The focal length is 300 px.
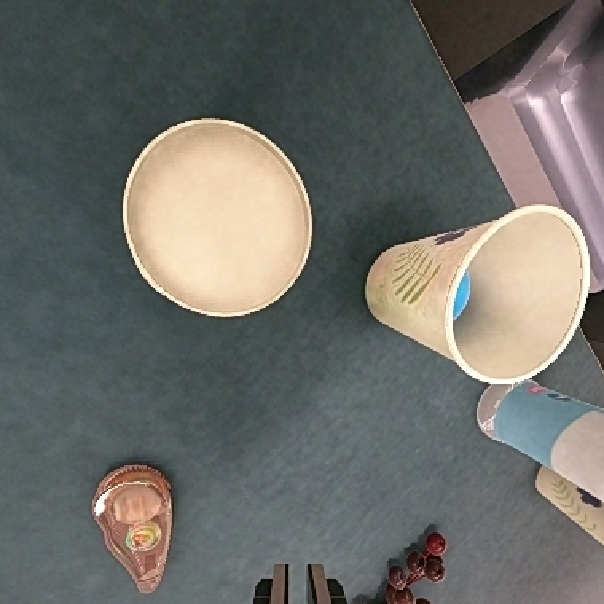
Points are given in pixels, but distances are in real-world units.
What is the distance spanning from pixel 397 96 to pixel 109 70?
5.78 inches

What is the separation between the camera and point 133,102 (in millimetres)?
149

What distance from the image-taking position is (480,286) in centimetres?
18.9

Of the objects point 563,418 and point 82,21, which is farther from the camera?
point 563,418

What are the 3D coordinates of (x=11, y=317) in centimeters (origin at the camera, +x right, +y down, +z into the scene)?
(-14.1, 0.9, 13.9)

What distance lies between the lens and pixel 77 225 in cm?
14.5

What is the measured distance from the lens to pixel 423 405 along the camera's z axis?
233 mm

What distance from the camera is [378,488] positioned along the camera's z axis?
231mm

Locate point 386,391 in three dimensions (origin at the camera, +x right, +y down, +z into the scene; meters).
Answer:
(0.061, 0.068, 0.219)

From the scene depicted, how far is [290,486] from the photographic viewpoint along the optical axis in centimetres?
20.3

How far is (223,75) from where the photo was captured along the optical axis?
16.1 cm

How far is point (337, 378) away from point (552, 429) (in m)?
0.145

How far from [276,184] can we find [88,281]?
0.114 meters

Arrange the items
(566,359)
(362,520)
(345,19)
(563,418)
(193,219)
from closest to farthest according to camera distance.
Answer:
1. (193,219)
2. (345,19)
3. (563,418)
4. (362,520)
5. (566,359)

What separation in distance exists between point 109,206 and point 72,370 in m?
0.086

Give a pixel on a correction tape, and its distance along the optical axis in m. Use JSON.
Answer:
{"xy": [129, 493], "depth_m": 0.152}

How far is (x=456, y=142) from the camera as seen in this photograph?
0.210m

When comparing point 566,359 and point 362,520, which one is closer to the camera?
point 362,520

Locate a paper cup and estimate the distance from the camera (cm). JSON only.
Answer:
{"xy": [238, 190], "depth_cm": 9.5}
